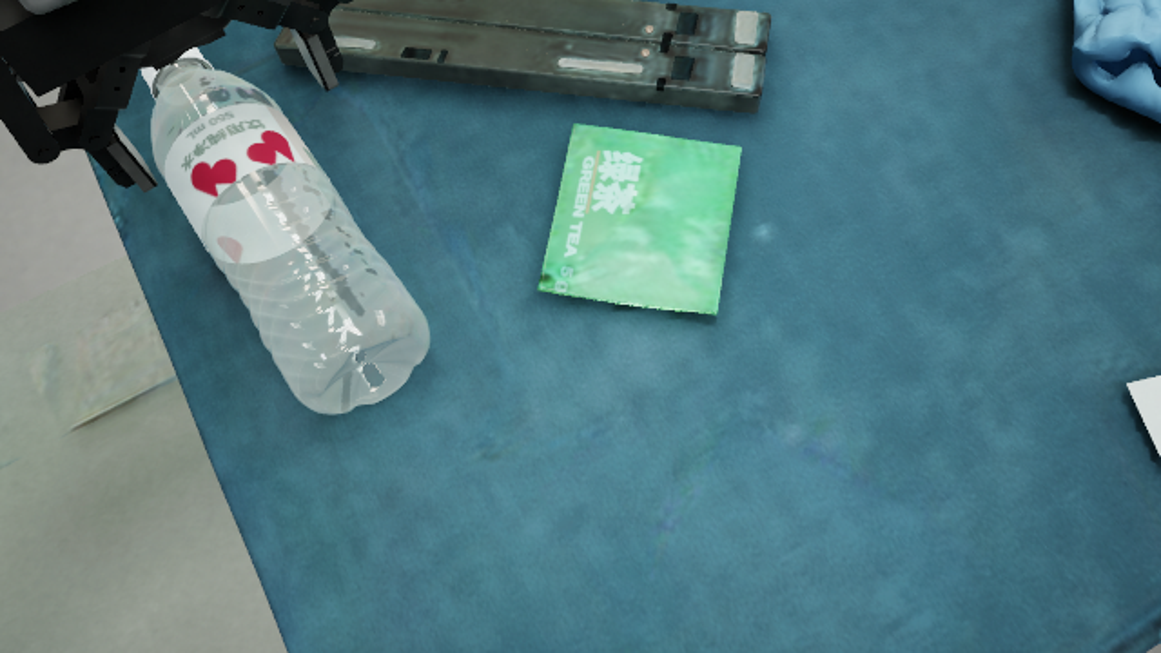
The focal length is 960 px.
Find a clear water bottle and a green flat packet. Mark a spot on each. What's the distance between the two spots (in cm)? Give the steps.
Clear water bottle: at (298, 291), depth ~ 39.8 cm
Green flat packet: at (672, 247), depth ~ 45.9 cm
Gap across the image ~ 16.2 cm
Depth gap = 45.9 - 39.8 = 6.1 cm
Straight-line distance = sqrt(gap across the image**2 + depth gap**2) = sqrt(16.2**2 + 6.1**2) = 17.3 cm
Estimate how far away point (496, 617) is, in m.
0.40
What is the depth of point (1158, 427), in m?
0.41
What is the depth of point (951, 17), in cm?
52.7
